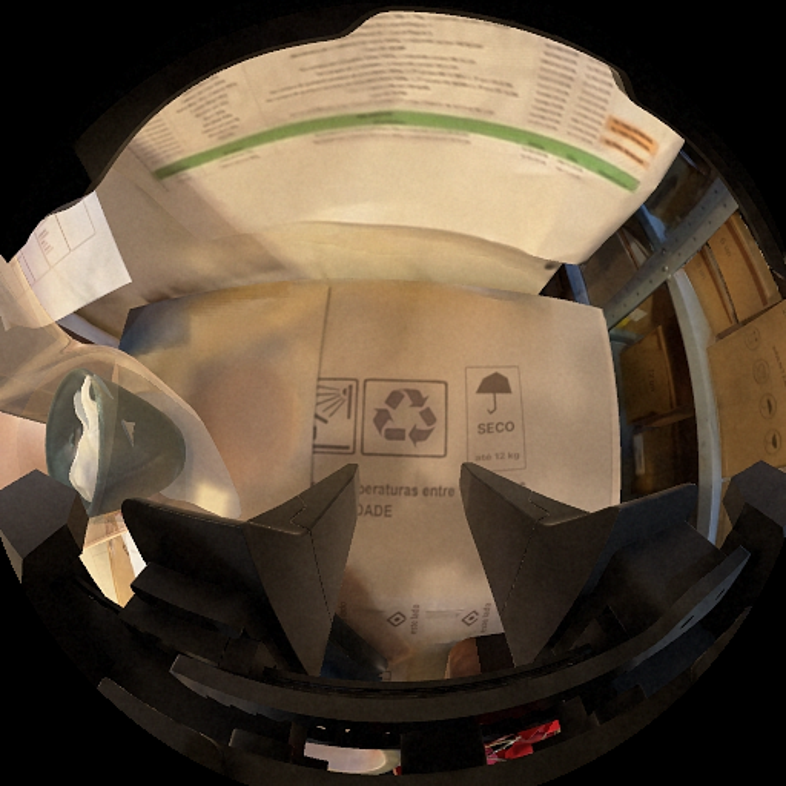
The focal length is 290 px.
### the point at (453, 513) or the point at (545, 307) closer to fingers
That's the point at (453, 513).

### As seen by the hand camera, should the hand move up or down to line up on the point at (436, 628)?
Shift down, then it points at the point at (436, 628).

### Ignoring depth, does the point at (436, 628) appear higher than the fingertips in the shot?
No.

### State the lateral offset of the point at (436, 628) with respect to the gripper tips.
Around 27 millimeters right.

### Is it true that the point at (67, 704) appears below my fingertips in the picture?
Yes.

